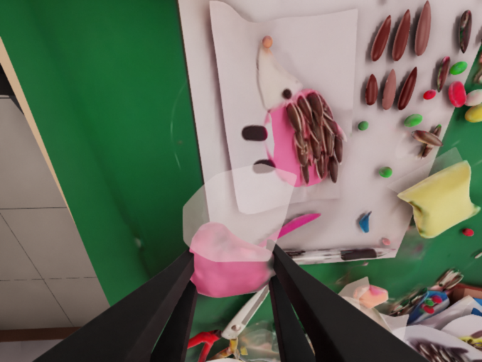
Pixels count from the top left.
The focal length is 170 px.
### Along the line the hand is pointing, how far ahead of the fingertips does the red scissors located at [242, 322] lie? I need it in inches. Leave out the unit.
1.8

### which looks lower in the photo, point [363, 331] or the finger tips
point [363, 331]

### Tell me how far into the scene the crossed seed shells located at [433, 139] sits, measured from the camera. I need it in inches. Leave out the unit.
5.5

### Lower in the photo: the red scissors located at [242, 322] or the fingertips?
the red scissors located at [242, 322]

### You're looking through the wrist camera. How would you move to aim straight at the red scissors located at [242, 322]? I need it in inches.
0.3 to the right; 6.6 down

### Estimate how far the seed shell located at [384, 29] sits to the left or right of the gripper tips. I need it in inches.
4.0 to the right

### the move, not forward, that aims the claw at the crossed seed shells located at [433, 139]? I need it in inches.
6.5 to the right; 2.3 up

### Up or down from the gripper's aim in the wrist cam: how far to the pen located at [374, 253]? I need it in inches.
2.5 down

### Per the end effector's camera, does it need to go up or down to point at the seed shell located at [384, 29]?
up

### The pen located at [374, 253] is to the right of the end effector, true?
yes

